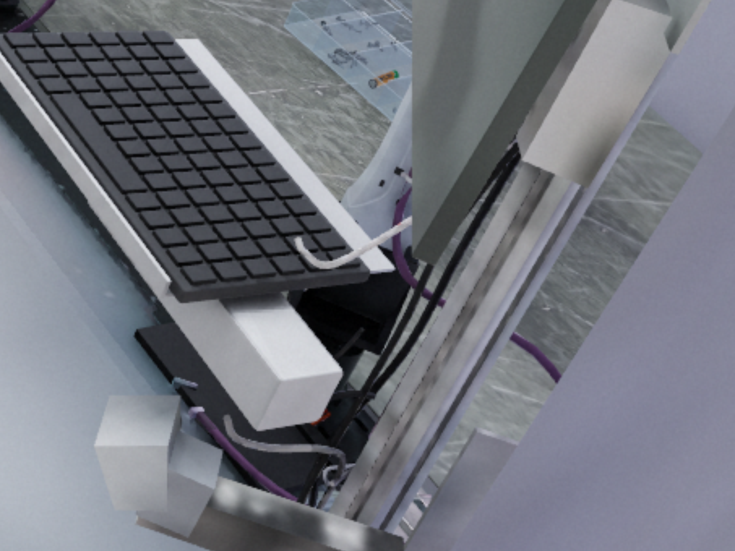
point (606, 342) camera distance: 1.01 m
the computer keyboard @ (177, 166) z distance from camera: 1.08 m
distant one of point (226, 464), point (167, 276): Point (226, 464)
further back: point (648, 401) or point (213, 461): Point (648, 401)
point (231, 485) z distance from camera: 1.00 m
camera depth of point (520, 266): 1.01 m
